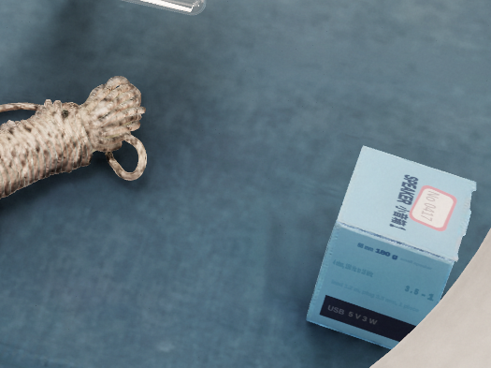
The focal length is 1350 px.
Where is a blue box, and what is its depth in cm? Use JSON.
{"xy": [376, 298], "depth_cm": 78.4}
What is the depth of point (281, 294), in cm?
82.9
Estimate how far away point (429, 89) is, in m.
0.992
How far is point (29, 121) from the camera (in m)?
0.860
